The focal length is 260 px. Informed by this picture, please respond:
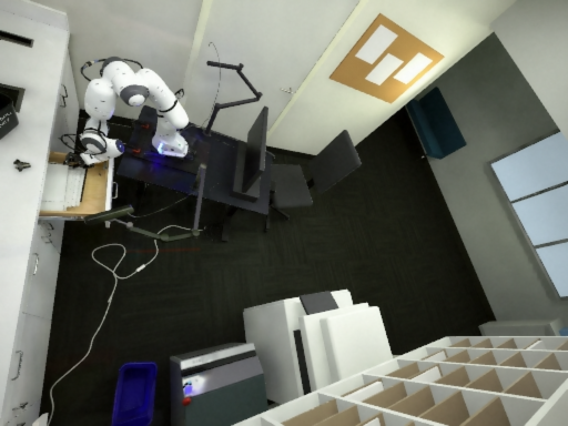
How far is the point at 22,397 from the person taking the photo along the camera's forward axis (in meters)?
1.205

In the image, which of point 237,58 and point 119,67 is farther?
point 237,58

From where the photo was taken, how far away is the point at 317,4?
1.759 metres

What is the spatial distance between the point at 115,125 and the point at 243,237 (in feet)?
5.320

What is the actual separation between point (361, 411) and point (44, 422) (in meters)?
1.303

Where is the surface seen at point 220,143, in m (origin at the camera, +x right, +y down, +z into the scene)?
(-0.499, -0.543, 1.996)

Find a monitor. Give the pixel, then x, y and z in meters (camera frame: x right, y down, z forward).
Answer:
[257,146], at (-0.174, -0.441, 1.705)

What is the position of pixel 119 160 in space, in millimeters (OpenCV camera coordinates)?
(-1501, -480, 2324)

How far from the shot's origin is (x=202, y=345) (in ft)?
6.840

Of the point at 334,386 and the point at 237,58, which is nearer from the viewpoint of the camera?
the point at 334,386

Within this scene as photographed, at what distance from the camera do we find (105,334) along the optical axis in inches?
71.43

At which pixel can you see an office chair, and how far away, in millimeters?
[286,178], 2491 millimeters

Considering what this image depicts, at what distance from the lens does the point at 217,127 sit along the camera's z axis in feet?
8.862

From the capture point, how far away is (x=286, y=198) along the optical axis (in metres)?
2.392

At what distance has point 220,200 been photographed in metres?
1.803

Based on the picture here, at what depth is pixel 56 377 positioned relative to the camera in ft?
5.299

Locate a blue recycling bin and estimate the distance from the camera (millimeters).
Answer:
[127, 408], 1718 millimeters

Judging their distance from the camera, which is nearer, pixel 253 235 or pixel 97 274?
pixel 97 274

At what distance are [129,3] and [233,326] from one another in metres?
2.450

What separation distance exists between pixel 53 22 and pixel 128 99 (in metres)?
1.141
